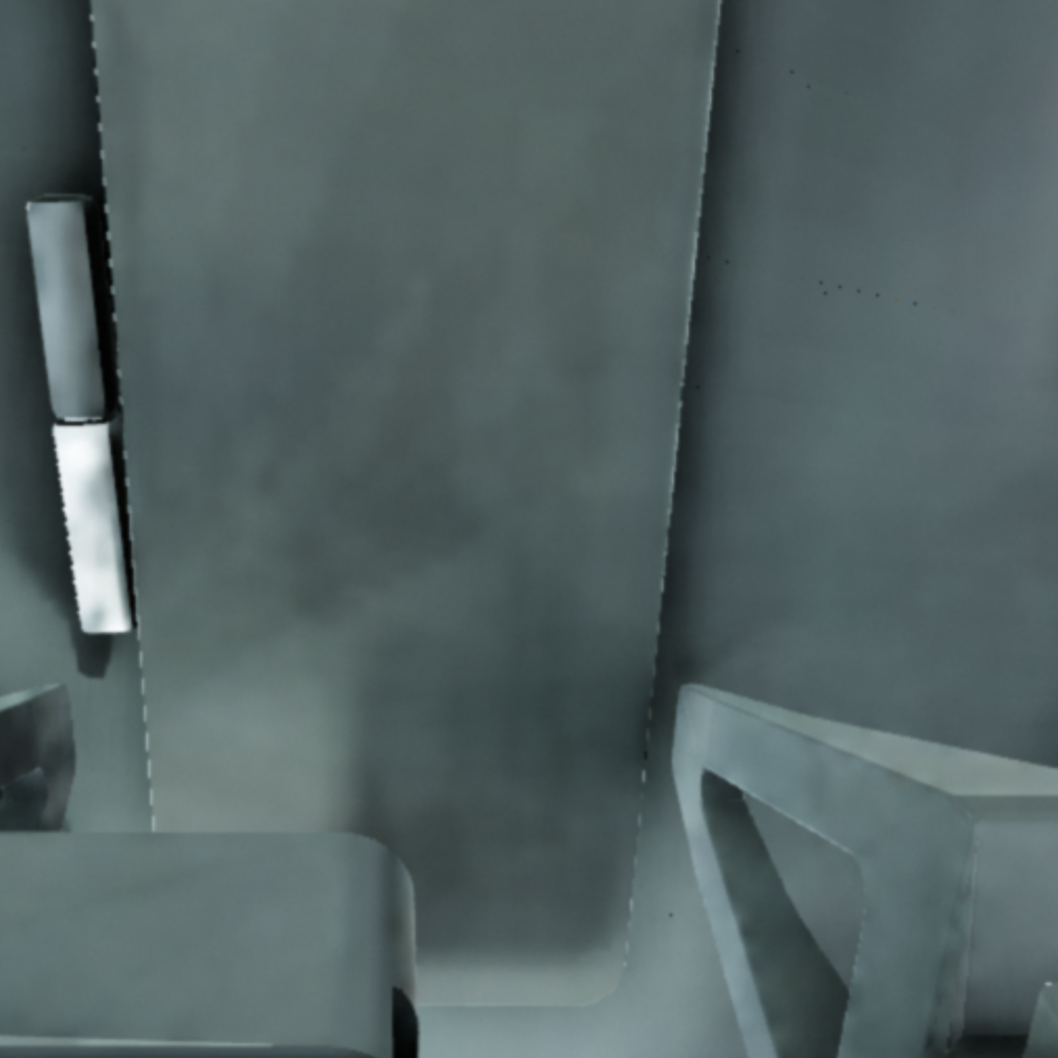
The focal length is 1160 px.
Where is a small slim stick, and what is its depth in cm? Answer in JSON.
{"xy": [92, 468], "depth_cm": 15.9}
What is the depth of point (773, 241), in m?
0.157
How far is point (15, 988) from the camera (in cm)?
7.7
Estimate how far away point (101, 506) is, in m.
0.161
